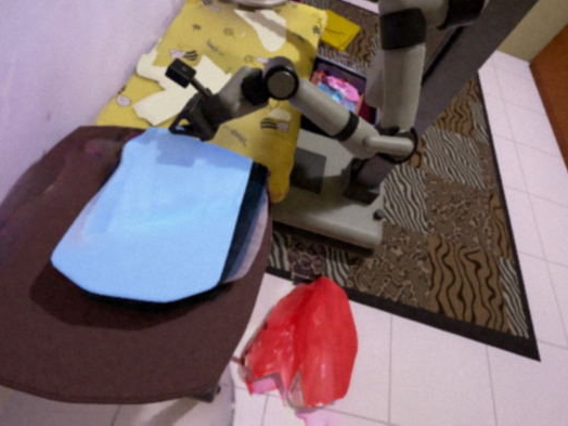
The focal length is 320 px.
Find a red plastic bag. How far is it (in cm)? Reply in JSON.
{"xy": [315, 326], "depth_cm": 111.4}
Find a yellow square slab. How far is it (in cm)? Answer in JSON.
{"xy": [334, 38], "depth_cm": 223.0}
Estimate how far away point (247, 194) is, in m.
0.69
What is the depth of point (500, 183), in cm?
189.7
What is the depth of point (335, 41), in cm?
221.3
